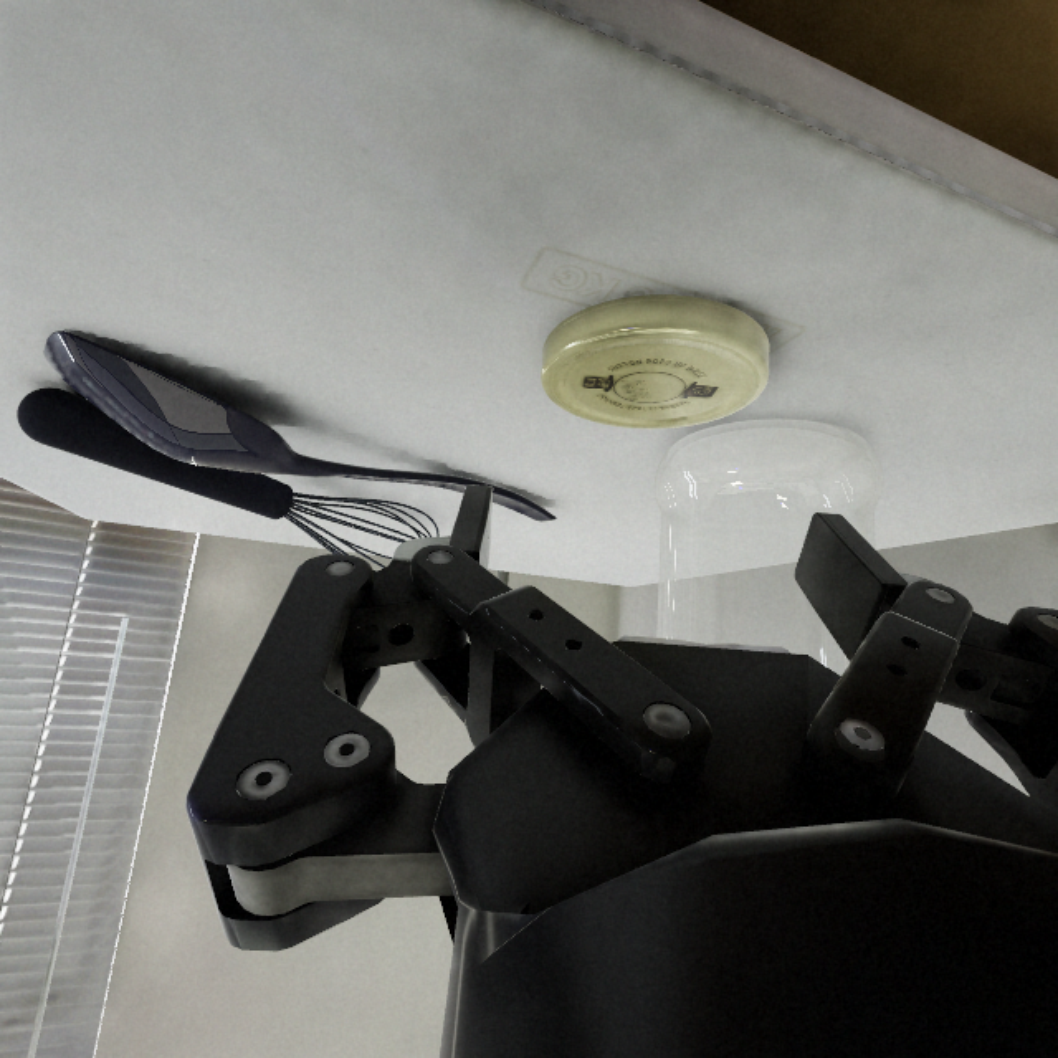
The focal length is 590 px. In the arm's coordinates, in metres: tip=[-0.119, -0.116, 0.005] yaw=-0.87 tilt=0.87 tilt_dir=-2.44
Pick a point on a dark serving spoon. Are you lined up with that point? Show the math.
Dark serving spoon: at (162, 425)
Spot straight below the gripper: (647, 392)
Offset right in the picture ≈ -0.167 m
Offset up in the picture ≈ -0.035 m
Picture right, in the arm's axes = (cos(yaw), sin(yaw)) = (cos(-0.87), sin(-0.87)) = (0.645, -0.764)
Picture up, in the arm's axes = (-sin(yaw), cos(yaw)) = (0.764, 0.645)
Move = offset right × picture right + offset up × picture up = -0.167 × (0.645, -0.764) + (-0.035) × (0.764, 0.645) = (-0.134, 0.105) m
Target = tip + move = (-0.119, -0.116) + (-0.134, 0.105) = (-0.253, -0.011) m
Distance to move = √((-0.134)² + 0.105²) = 0.170 m
Lined up (within 0.02 m)? 0.170 ≥ 0.02, so no
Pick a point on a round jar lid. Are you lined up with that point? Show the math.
Round jar lid: at (614, 364)
Spot straight below the gripper: (647, 392)
Offset right in the picture ≈ -0.013 m
Offset up in the picture ≈ 0.015 m
Picture right, in the arm's axes = (cos(yaw), sin(yaw)) = (cos(-0.87), sin(-0.87)) = (0.645, -0.764)
Picture up, in the arm's axes = (-sin(yaw), cos(yaw)) = (0.764, 0.645)
Move = offset right × picture right + offset up × picture up = -0.013 × (0.645, -0.764) + 0.015 × (0.764, 0.645) = (0.003, 0.020) m
Target = tip + move = (-0.119, -0.116) + (0.003, 0.020) = (-0.116, -0.096) m
Distance to move = √(0.003² + 0.020²) = 0.02022 m
Lined up (within 0.02 m)? 0.02022 ≥ 0.02, so no
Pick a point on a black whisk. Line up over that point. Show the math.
Black whisk: at (60, 422)
Spot straight below the gripper: (647, 392)
Offset right in the picture ≈ -0.222 m
Offset up in the picture ≈ -0.057 m
Picture right, in the arm's axes = (cos(yaw), sin(yaw)) = (cos(-0.87), sin(-0.87)) = (0.645, -0.764)
Picture up, in the arm's axes = (-sin(yaw), cos(yaw)) = (0.764, 0.645)
Move = offset right × picture right + offset up × picture up = -0.222 × (0.645, -0.764) + (-0.057) × (0.764, 0.645) = (-0.187, 0.133) m
Target = tip + move = (-0.119, -0.116) + (-0.187, 0.133) = (-0.306, 0.017) m
Distance to move = √((-0.187)² + 0.133²) = 0.229 m
Lined up already (within 0.02 m)? 0.229 ≥ 0.02, so no
